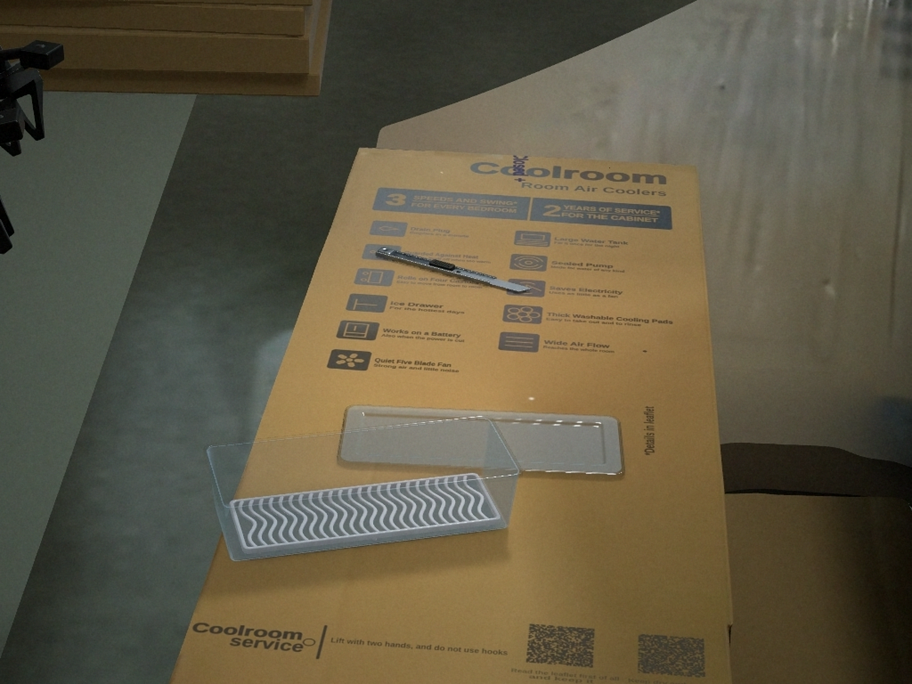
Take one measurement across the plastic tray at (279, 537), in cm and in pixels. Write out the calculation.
Actual span: about 29.6 cm
Opposite edges: (214, 503), (520, 466)
Span in the image = sqrt((520 - 214)^2 + (503 - 466)^2) = 308 px
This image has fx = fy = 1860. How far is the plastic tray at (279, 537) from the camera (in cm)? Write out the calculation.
Depth = focal length * actual span / span in the image = 1860 * 29.6 / 308 = 178.8 cm
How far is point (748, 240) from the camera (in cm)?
335.9
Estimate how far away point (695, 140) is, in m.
3.48
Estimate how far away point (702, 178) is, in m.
3.44
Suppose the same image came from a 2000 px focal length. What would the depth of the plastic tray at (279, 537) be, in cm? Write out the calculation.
Depth = focal length * actual span / span in the image = 2000 * 29.6 / 308 = 192.2 cm
